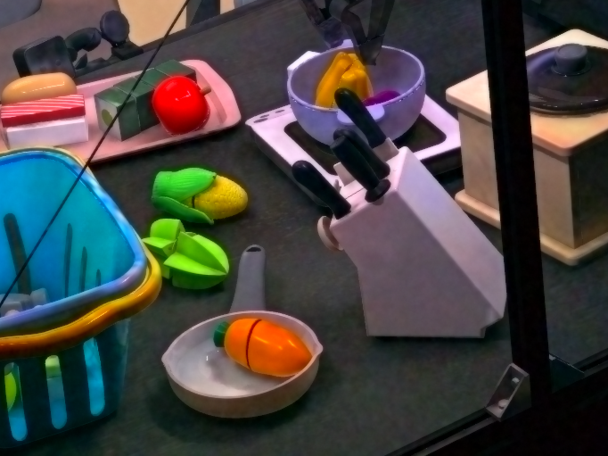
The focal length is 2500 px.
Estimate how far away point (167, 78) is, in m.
2.26
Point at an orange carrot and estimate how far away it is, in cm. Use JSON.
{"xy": [239, 347], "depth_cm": 189.8}
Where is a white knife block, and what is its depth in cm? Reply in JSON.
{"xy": [390, 241], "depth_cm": 189.2}
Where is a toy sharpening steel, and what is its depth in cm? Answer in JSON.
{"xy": [373, 192], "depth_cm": 187.6}
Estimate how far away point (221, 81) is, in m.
2.33
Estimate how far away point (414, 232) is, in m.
1.89
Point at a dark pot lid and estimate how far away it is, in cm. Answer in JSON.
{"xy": [572, 88], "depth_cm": 200.7}
